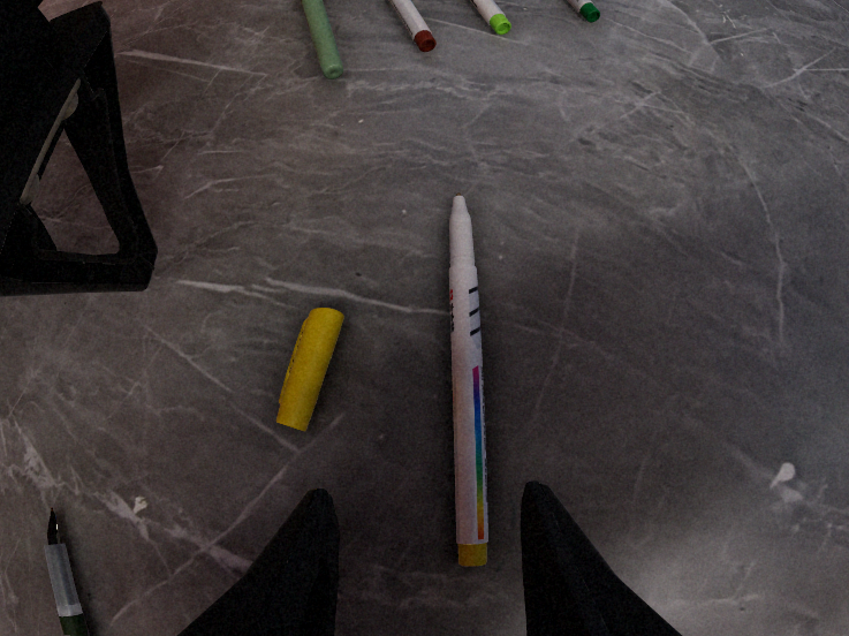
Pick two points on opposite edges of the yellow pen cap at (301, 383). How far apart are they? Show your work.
True span ≈ 4.1 cm
Endpoints: (288, 426), (327, 307)
Apparent span = sqrt((327 - 288)^2 + (426 - 307)^2) = 125 px
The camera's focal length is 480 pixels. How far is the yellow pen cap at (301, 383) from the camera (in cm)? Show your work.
Distance = focal length * true span / apparent span = 480 * 4.1 / 125 = 15.7 cm
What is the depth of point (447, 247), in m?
0.177
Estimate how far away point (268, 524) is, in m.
0.154
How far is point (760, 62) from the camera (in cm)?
19.9
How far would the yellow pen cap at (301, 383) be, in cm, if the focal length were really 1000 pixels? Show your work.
Distance = focal length * true span / apparent span = 1000 * 4.1 / 125 = 32.8 cm
